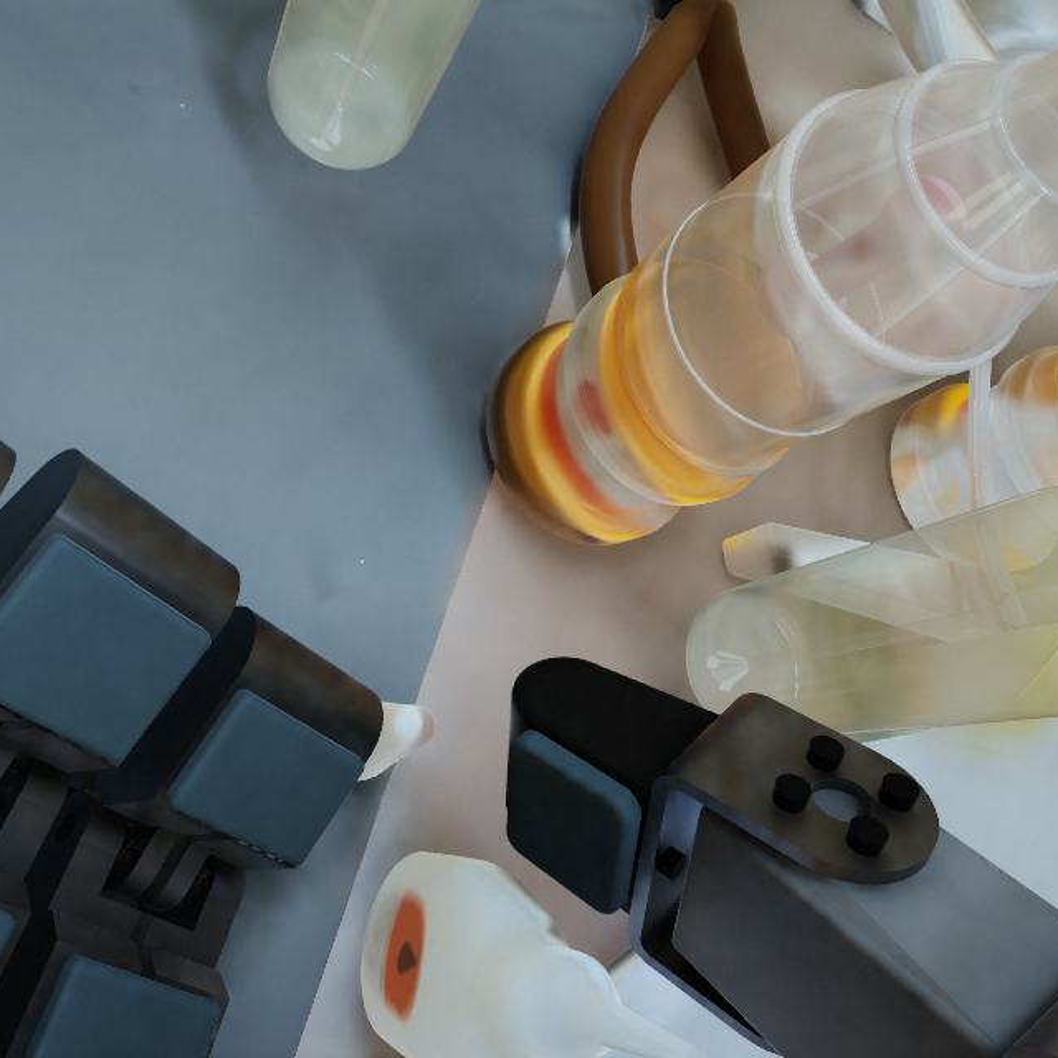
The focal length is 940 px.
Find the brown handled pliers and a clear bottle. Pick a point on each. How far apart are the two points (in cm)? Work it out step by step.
Brown handled pliers: pixel (627, 121), depth ≈ 21.9 cm
Clear bottle: pixel (749, 333), depth ≈ 13.1 cm
Difference in the image plane ≈ 6.8 cm
Depth difference = 21.9 − 13.1 = 8.8 cm
Distance = √(difference in the image plane² + depth difference²) = √(6.8² + 8.8²) = 11.1 cm
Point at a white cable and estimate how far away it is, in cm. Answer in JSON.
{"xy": [982, 402], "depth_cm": 19.4}
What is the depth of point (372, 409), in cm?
19.1
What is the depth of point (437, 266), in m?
0.205
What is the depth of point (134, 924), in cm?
11.9
